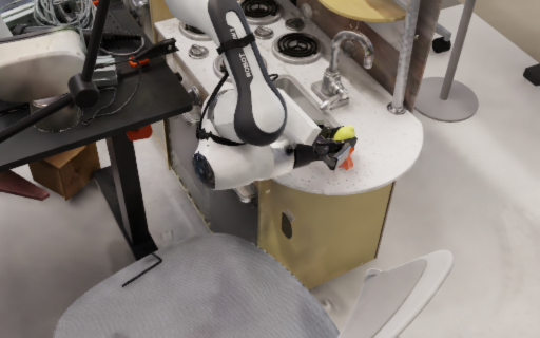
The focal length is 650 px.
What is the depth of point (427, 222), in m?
2.003
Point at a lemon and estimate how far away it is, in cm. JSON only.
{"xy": [345, 130], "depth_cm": 131.6}
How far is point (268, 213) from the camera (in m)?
1.475
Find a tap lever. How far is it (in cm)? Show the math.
Location: (339, 94)
Edge pixels: (322, 110), (344, 88)
Size in the image = sqrt((344 - 322)^2 + (110 - 88)^2) = 31 px
Actual size ≈ 7.3 cm
Distance = focal length * actual size / size in the image = 650 * 7.3 / 31 = 153.1 cm
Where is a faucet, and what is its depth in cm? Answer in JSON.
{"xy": [333, 64], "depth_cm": 145.6}
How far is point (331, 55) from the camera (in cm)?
144.2
